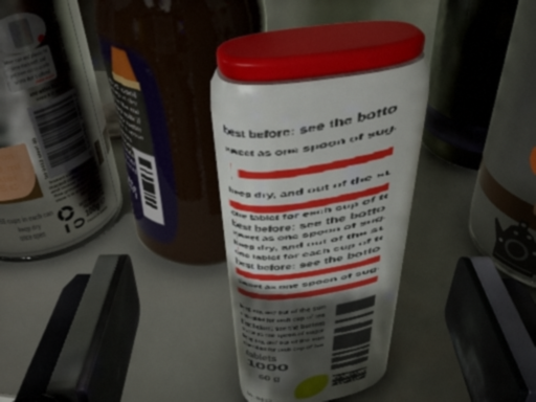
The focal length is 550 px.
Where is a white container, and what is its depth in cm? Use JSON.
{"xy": [358, 123], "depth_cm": 11.7}
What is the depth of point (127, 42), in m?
0.17
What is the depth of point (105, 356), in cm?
10.6
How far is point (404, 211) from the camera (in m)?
0.14
